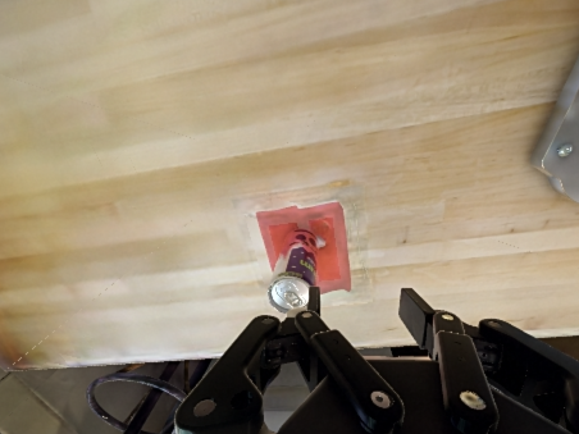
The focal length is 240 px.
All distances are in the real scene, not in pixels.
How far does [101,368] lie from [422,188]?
1124 millimetres

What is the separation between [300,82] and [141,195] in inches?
11.01

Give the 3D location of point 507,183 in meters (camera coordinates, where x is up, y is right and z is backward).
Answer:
(0.040, 0.300, -0.303)

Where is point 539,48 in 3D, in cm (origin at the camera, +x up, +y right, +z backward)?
(17.7, 27.5, -26.0)

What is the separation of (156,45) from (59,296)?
489 mm

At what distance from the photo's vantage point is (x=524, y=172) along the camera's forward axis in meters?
0.295

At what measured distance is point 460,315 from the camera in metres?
0.376

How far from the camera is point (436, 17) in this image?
271 millimetres

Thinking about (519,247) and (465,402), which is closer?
(465,402)

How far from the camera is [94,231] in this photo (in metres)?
0.434

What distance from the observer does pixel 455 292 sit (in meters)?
0.364

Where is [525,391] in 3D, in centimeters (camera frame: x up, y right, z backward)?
(-6.9, 9.5, -7.6)

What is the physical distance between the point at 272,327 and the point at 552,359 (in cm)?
10.8

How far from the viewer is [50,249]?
46.1cm

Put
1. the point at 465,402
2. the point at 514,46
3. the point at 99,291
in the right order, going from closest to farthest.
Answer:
the point at 465,402 → the point at 514,46 → the point at 99,291

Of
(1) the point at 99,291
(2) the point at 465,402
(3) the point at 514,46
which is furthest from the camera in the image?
(1) the point at 99,291

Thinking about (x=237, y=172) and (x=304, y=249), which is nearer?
(x=304, y=249)

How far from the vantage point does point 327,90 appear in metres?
0.310

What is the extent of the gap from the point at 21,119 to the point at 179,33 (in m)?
0.257

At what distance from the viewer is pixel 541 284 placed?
0.335 meters

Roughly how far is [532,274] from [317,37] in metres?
0.457

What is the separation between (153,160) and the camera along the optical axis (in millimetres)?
376
